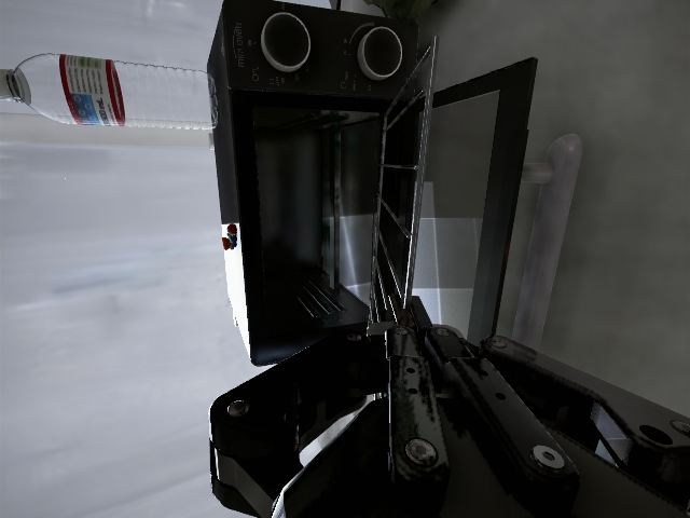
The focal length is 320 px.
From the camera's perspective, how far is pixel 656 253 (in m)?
0.19

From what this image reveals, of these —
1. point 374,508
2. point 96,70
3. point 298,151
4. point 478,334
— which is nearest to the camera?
point 374,508

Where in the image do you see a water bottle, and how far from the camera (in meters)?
(168, 96), 0.343 meters

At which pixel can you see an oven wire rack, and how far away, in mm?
(427, 52), 127 mm

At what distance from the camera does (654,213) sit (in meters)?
0.19

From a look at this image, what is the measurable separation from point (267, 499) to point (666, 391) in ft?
0.82

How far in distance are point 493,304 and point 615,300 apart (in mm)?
78

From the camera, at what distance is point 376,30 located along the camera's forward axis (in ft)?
0.95

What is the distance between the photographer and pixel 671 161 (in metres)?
0.18

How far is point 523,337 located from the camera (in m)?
0.24

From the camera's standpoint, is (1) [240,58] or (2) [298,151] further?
(2) [298,151]

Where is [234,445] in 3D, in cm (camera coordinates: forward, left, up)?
(7.6, 2.6, -4.4)

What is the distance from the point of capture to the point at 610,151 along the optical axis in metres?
0.21

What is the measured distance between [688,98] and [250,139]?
30.4cm

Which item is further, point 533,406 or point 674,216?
point 674,216

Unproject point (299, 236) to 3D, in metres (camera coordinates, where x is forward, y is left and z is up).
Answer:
(0.556, 0.079, 0.038)

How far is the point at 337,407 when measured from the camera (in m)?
0.11

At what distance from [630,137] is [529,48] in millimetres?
104

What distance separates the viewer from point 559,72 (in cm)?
22.9
